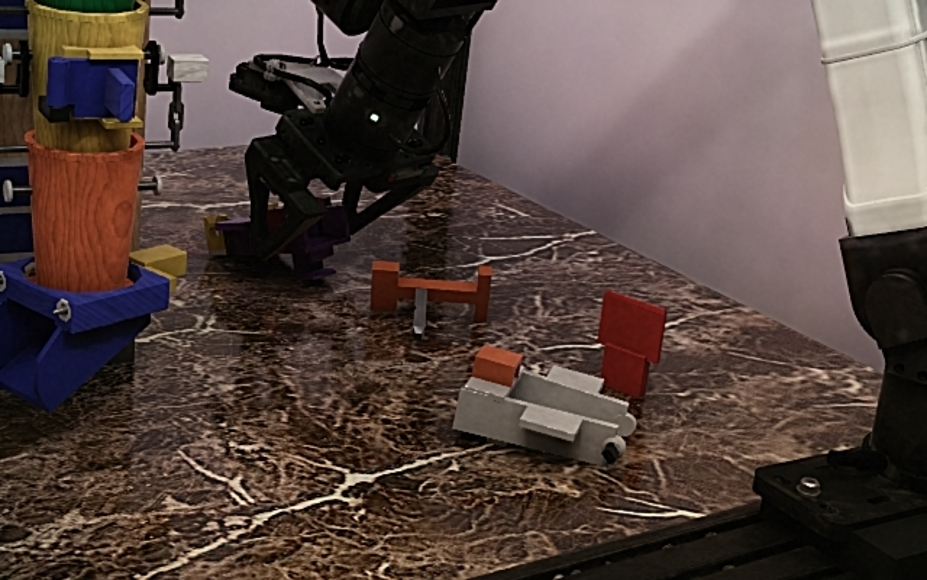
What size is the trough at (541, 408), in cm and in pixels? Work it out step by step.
Actual size ≈ 10.6 cm
Edge pixels: (462, 385), (628, 435)
Size in the image = √((628 - 462)² + (435 - 385)²) = 173 px
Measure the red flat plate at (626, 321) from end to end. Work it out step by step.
Actual size ≈ 6.2 cm
Edge pixels: (620, 392), (636, 299)
Size in the image = √((636 - 620)² + (392 - 299)²) = 94 px
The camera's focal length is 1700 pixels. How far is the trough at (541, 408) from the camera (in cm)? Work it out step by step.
Distance = focal length · actual size / size in the image = 1700 · 10.6 / 173 = 104.2 cm
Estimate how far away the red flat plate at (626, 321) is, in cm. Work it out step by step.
Distance = focal length · actual size / size in the image = 1700 · 6.2 / 94 = 112.1 cm
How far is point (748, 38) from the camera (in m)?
1.314
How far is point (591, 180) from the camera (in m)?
1.487
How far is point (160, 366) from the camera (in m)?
1.034
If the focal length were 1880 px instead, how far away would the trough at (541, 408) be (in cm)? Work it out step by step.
Distance = focal length · actual size / size in the image = 1880 · 10.6 / 173 = 115.2 cm
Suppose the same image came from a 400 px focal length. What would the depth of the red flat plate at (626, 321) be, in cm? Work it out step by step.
Distance = focal length · actual size / size in the image = 400 · 6.2 / 94 = 26.4 cm
